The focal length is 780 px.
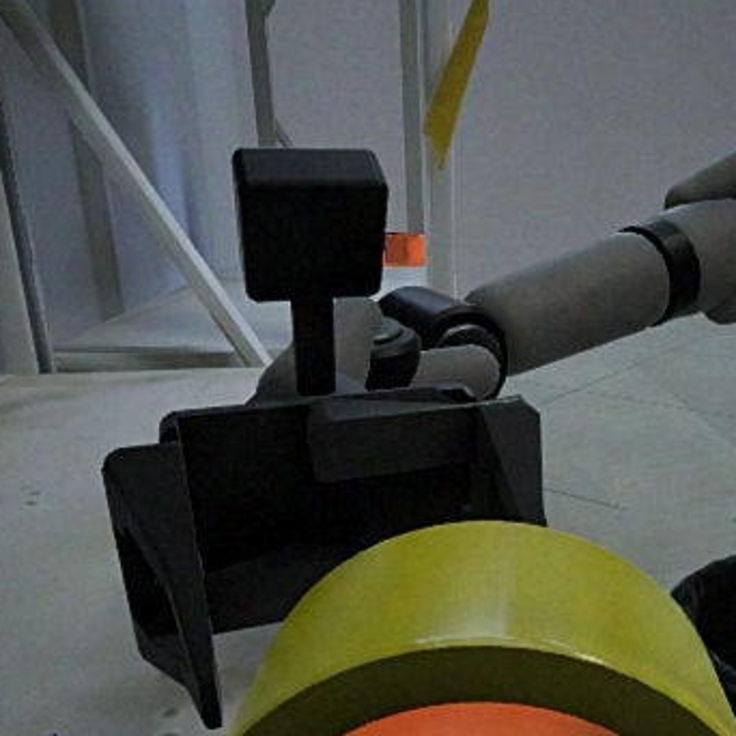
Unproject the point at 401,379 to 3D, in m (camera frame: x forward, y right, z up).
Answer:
(0.348, 0.017, -0.006)

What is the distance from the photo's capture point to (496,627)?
10.7cm

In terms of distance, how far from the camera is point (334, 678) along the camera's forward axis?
10.9cm

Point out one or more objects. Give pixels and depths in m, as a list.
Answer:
- yellow tape roll (388, 631): 0.113 m

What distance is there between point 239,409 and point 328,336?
0.124 ft

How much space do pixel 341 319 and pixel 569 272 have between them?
0.152m

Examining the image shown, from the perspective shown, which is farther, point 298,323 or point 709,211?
point 709,211

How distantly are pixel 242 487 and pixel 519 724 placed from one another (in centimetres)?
17.3

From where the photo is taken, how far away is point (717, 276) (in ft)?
1.484

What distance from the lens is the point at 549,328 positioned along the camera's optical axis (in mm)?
412

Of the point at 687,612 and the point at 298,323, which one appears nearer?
the point at 298,323

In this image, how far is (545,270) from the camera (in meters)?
0.427

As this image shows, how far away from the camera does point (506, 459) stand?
0.227 m

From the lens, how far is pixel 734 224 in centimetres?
46.0

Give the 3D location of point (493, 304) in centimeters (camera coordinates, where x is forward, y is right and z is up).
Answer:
(41.0, 6.8, 3.3)

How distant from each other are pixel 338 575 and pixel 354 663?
0.121 ft

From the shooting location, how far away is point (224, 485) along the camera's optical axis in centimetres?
26.3
